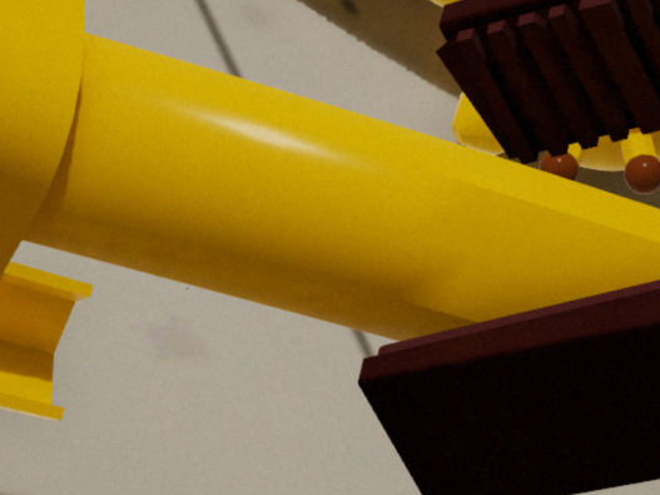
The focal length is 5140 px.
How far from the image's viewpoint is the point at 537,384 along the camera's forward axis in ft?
1.851

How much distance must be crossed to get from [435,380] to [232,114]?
4.2 cm

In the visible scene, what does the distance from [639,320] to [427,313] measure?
0.122 feet

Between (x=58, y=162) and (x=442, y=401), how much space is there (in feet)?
0.177

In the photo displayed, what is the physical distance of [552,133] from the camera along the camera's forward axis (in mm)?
622

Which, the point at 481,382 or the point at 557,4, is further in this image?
the point at 557,4

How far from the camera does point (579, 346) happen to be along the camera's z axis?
559 mm

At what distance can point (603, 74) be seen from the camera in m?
0.615

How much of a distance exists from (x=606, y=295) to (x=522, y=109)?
0.206ft

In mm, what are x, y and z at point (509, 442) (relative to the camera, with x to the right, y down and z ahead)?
(20, 22, 571)

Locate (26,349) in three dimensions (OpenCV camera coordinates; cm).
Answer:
(-5.0, 1.7, 84.3)

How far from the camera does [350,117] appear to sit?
59.0 cm

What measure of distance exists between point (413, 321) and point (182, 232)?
0.028m

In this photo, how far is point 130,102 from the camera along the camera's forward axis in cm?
58.9

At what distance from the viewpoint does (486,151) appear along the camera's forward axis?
0.968 m

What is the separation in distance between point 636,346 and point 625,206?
0.039 m

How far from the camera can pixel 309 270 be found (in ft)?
1.917

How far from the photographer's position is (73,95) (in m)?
0.588

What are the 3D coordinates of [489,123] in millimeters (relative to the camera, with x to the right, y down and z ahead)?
(19, -15, 625)
